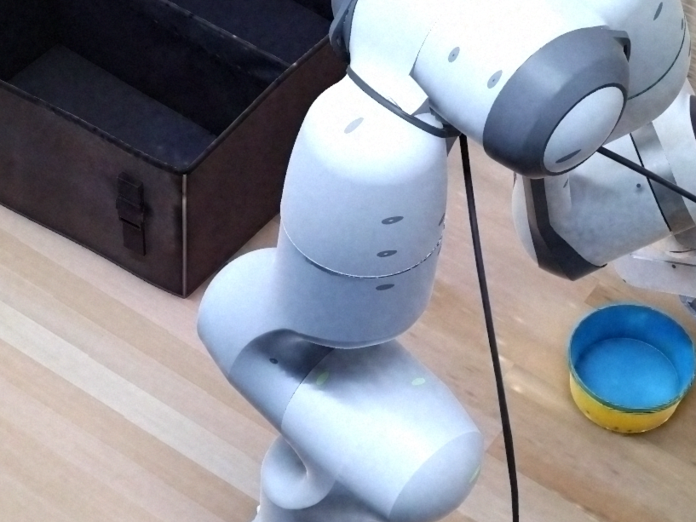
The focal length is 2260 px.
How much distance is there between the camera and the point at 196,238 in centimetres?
208.5

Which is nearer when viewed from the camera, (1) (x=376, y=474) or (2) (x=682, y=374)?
(1) (x=376, y=474)

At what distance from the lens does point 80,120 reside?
2.021 metres

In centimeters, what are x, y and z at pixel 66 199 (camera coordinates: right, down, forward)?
(-26.6, -5.8, 213.1)

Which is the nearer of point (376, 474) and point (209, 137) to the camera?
point (376, 474)

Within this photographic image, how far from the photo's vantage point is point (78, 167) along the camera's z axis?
2.079 metres

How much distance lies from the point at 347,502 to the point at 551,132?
1.224 feet

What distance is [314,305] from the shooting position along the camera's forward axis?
4.988 feet

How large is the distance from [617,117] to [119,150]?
697 mm

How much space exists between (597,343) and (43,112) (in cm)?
55.7

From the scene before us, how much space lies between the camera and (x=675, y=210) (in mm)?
1772

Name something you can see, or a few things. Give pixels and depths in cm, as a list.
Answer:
- blue bowl [630,368]: 210.8 cm
- yellow bowl [585,401]: 206.2 cm

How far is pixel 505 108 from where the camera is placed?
4.569 ft

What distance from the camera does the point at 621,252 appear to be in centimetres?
179.9

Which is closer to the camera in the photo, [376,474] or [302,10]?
[376,474]

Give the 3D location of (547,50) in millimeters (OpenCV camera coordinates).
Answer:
(122, -129, 1389)

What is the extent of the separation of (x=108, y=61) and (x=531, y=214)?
0.678 metres

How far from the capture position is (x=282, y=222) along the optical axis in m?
1.506
